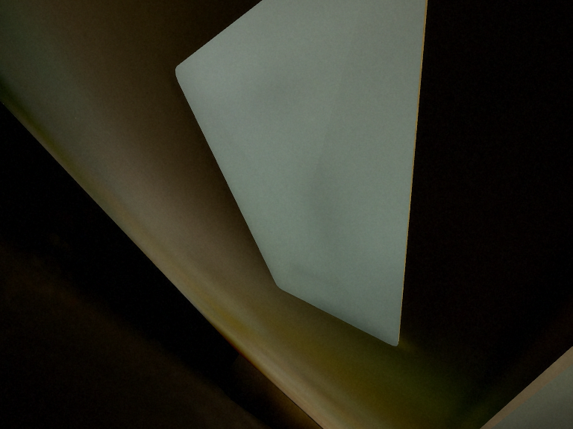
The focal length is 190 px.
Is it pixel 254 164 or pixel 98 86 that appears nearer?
pixel 254 164

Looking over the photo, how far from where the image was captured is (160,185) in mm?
144

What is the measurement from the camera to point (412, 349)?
82 millimetres

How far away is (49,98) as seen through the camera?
0.179 metres

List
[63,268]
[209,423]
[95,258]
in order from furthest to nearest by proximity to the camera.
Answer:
[95,258] > [63,268] > [209,423]

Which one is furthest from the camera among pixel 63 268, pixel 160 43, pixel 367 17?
pixel 63 268

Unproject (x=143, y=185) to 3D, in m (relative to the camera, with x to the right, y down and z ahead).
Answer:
(-0.126, -0.025, 0.171)

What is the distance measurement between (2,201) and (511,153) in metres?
0.664

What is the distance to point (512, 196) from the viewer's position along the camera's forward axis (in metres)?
0.035

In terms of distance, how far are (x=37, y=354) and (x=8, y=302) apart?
5.6 cm

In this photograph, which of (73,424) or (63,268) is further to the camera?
(63,268)

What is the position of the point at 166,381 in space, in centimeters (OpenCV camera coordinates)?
(-16.9, 23.4, 27.1)

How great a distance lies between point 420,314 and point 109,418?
0.205m

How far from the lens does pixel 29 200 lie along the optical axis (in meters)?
0.485

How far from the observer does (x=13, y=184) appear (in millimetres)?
463

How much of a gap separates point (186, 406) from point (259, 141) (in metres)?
0.363

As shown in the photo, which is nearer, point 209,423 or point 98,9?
point 98,9

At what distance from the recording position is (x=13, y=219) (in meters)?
0.330

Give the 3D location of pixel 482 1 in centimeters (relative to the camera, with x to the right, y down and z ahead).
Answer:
(2.6, -2.8, 2.5)

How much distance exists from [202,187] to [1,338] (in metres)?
0.152

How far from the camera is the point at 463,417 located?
91 mm

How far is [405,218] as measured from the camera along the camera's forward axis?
0.047 m

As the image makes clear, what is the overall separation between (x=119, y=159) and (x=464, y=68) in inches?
8.70
